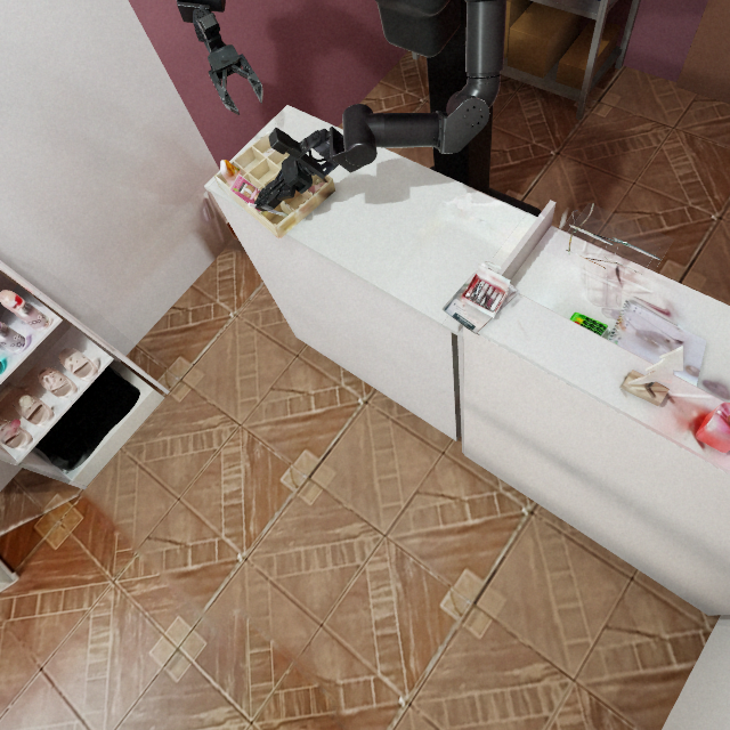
Is the red white open box at (503,284) set back farther from the camera than pixel (106,430)? Yes or no?
No

depth of pixel (121,357)
Give it in metres.
About 2.22 m

Given pixel (153,54) and pixel (164,197), return the one closer to the camera.
Pixel (153,54)

Tell me how far into the scene pixel (226,139) sits, measured from the camera. Give it in metres.
About 2.51 m

Is the gap between the camera and pixel (34,234) smaller than 0.8 m? Yes or no?
No

I'd like the distance from the camera to pixel (106,114). Give it in metres.
About 2.01 m

